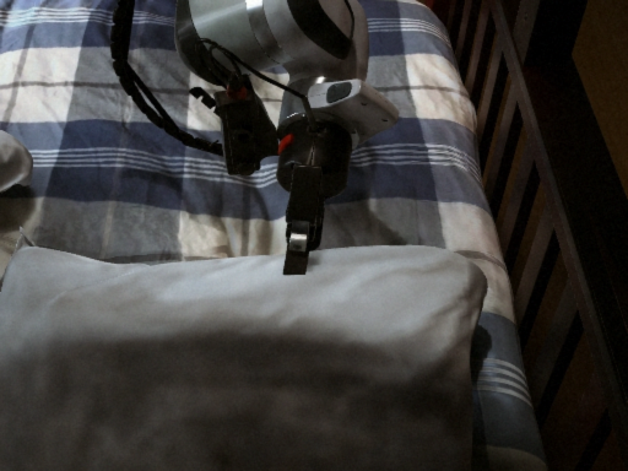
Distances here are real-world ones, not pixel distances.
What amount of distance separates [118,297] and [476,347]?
35.1cm

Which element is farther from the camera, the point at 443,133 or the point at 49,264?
the point at 443,133

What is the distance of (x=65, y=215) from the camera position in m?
0.966

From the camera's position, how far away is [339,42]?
34.32 inches

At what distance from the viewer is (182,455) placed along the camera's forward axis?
0.589m

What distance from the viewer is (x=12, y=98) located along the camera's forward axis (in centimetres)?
114.0

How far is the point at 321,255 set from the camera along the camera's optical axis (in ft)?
2.692

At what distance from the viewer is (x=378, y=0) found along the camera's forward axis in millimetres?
1337

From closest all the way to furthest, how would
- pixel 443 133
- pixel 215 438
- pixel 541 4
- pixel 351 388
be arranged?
pixel 215 438 → pixel 351 388 → pixel 541 4 → pixel 443 133

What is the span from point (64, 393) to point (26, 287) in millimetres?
152

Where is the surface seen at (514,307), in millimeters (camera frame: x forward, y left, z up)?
(929, -218, -78)

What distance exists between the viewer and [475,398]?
0.802 metres

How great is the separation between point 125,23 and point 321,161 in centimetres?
28.1

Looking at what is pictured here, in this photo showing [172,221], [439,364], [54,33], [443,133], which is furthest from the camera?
[54,33]

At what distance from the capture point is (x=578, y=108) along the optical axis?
2.626 ft

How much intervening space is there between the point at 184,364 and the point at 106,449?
0.096 metres

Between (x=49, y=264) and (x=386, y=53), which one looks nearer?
(x=49, y=264)

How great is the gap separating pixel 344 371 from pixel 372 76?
0.592m

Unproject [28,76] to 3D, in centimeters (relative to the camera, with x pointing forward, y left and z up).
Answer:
(116.4, 38.8, 21.6)

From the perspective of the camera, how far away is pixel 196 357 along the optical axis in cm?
69.7

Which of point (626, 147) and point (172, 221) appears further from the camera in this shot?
point (626, 147)

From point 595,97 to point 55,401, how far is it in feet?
6.379

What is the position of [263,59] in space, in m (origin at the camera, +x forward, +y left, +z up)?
(0.880, 0.052, 0.181)
